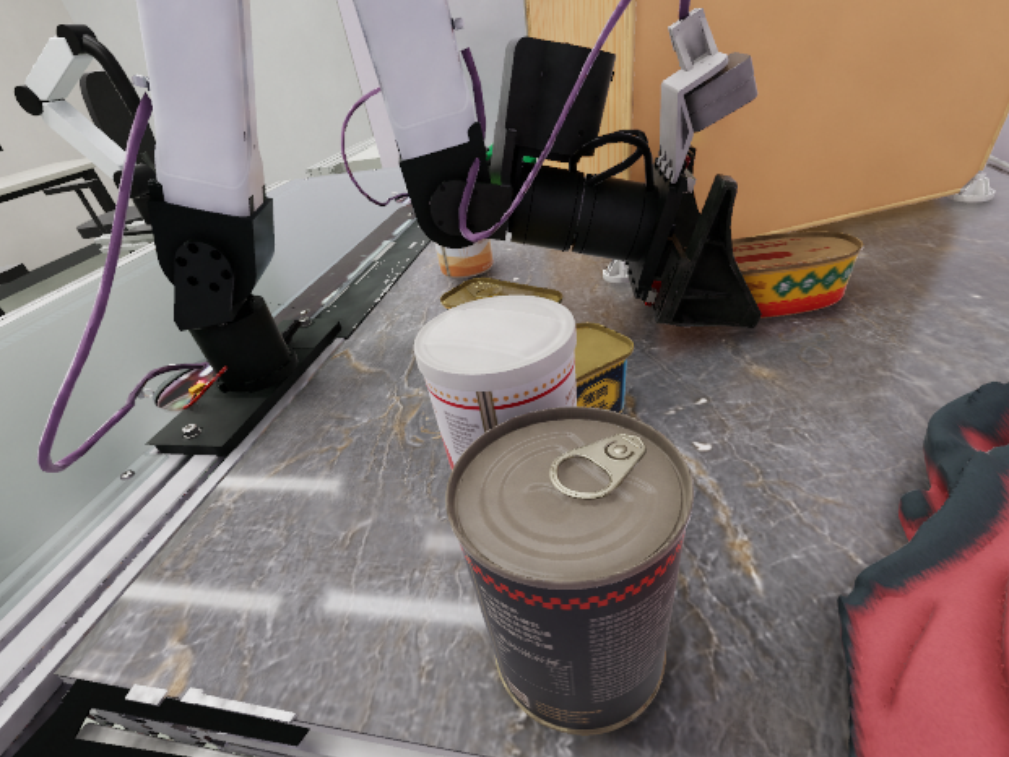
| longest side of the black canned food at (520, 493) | 121 millimetres |
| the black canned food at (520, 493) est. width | 64 millimetres |
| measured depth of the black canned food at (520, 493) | 151 millimetres |
